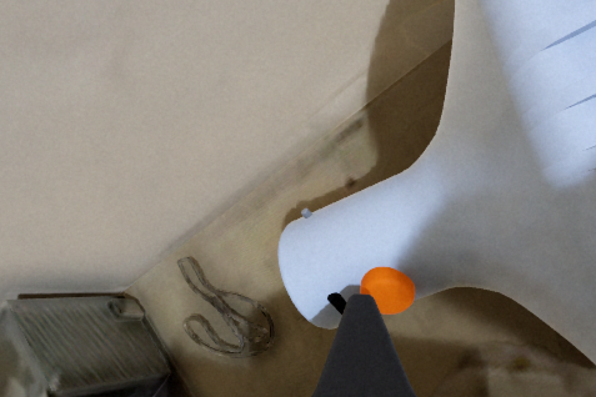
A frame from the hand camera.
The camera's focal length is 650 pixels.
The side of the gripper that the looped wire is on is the left.
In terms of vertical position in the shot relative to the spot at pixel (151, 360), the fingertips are further up.
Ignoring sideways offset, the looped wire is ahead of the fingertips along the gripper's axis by 7.2 centimetres.
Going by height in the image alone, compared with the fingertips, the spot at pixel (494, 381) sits lower.
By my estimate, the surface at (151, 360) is 25.2 centimetres from the camera.
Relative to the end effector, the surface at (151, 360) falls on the left.
